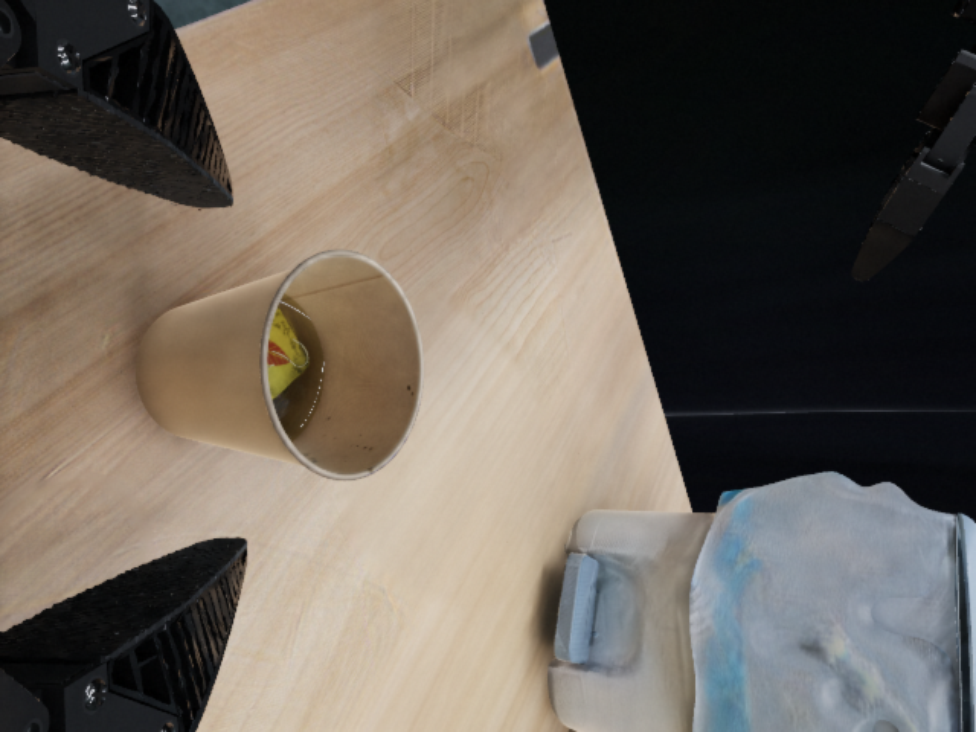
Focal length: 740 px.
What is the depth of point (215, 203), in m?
0.184
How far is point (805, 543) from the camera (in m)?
0.438
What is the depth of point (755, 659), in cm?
41.5
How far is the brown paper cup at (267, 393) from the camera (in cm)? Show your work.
Real span: about 9.6 cm
Endpoints: (169, 431), (420, 334)
Span in the image = sqrt((420 - 169)^2 + (431 - 334)^2) = 269 px
Distance = focal length * real span / span in the image = 740 * 9.6 / 269 = 26.4 cm
